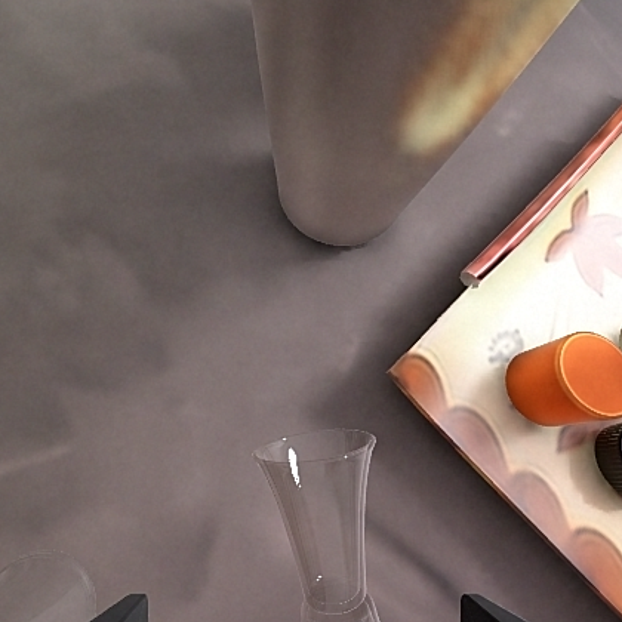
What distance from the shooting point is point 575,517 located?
0.165 meters

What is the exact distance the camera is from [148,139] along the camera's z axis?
21.5 centimetres

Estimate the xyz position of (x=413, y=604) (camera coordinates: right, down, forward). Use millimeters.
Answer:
(37, 110, 165)

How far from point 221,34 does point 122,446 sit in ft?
0.759

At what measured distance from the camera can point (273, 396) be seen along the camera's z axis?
0.183 metres

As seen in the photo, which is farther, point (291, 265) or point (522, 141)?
point (522, 141)

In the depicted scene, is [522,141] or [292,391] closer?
[292,391]

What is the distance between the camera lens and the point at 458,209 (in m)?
0.220

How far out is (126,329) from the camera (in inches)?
7.26

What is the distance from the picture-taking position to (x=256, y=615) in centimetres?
15.8

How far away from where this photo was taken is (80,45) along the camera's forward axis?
0.754 feet

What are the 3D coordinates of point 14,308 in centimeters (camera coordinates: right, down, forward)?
(-13.5, -0.1, 18.2)

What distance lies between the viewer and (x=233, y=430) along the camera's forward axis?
0.580 feet

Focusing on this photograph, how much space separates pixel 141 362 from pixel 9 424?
0.189 ft

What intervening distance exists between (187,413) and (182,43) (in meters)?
0.209

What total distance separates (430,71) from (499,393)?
128 millimetres

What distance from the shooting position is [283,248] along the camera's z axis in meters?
0.204

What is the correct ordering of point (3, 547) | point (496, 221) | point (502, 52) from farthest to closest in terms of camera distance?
point (496, 221) > point (3, 547) > point (502, 52)

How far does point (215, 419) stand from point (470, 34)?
15.4 centimetres

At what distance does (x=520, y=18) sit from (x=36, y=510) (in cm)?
21.5

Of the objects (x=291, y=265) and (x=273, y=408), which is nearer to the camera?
(x=273, y=408)

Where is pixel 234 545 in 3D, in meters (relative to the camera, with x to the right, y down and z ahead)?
(-0.030, 0.090, 0.164)

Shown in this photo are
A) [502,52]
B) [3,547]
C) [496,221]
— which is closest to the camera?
[502,52]
